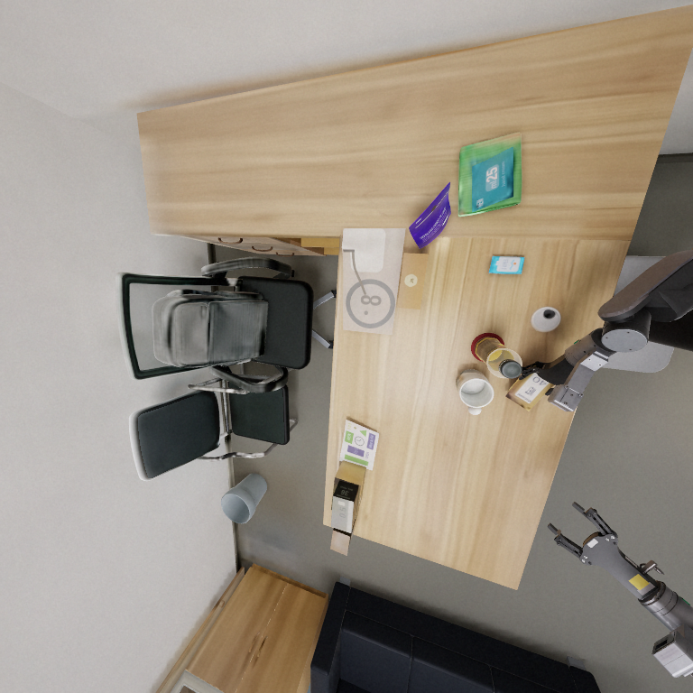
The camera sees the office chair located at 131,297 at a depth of 993 millimeters.
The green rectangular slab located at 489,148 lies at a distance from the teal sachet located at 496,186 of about 95 millimeters.
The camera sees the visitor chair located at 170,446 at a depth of 1349 millimeters.
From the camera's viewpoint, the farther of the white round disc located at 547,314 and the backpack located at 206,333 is the backpack.
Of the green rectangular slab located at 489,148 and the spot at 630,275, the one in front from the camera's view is the green rectangular slab located at 489,148.
